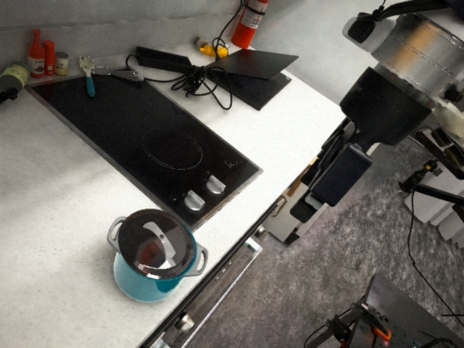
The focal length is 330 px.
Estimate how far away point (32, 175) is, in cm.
57.8
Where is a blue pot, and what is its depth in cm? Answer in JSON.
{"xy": [124, 278], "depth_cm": 46.6}
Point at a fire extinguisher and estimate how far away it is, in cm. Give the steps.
Location: (242, 38)
Edge pixels: (238, 18), (257, 25)
Size in pixels = sqrt((257 - 238)^2 + (25 - 18)^2) = 20 px
Actual size ≈ 8.3 cm
Depth = focal length * actual size / size in pixels = 330 * 8.3 / 20 = 137.0 cm
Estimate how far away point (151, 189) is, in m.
0.654
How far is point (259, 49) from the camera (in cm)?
152.0
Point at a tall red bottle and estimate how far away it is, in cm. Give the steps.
Location: (35, 62)
Edge pixels: (36, 29), (36, 78)
Size in pixels = 78 - 29 = 49 px
Actual size ≈ 10.9 cm
Depth = focal length * actual size / size in pixels = 330 * 10.9 / 49 = 73.4 cm
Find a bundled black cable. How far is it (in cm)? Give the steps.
Location: (193, 88)
Edge pixels: (185, 95), (202, 71)
Size in pixels = sqrt((202 - 185)^2 + (95 - 71)^2) = 29 px
Actual size ≈ 8.3 cm
Depth = focal length * actual size / size in pixels = 330 * 8.3 / 29 = 94.4 cm
